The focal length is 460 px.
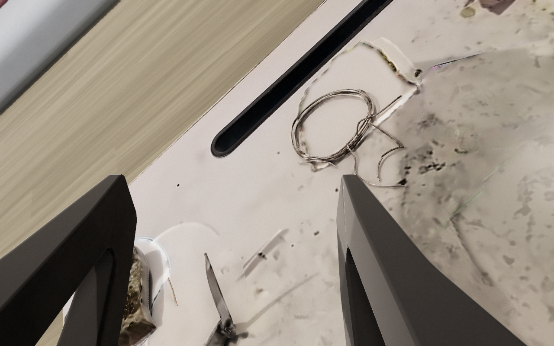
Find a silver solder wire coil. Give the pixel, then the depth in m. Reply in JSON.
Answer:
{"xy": [355, 140], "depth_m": 0.237}

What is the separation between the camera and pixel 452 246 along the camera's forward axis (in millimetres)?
187

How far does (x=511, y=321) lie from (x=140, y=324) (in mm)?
184

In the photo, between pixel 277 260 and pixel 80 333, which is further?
pixel 277 260

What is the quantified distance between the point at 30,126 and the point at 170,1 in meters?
0.507

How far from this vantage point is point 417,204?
0.204 m

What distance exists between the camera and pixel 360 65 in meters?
0.268

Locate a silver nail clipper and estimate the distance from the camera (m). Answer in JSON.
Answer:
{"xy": [229, 331], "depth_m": 0.218}

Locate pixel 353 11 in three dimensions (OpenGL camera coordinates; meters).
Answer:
(0.049, 0.103, -0.294)

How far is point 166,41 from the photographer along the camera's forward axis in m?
1.013

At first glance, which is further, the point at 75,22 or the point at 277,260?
the point at 75,22

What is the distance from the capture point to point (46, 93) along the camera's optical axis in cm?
127.6

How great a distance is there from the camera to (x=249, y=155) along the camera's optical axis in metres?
0.284

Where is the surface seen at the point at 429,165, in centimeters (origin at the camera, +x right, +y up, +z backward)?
(7.0, 0.3, -21.0)

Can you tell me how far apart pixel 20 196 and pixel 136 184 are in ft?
2.798

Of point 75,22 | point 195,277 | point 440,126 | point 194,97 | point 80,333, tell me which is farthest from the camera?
point 75,22

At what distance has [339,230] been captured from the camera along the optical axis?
98 millimetres

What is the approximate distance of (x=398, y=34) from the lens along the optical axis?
0.263m

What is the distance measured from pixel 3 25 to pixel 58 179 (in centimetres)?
66.3
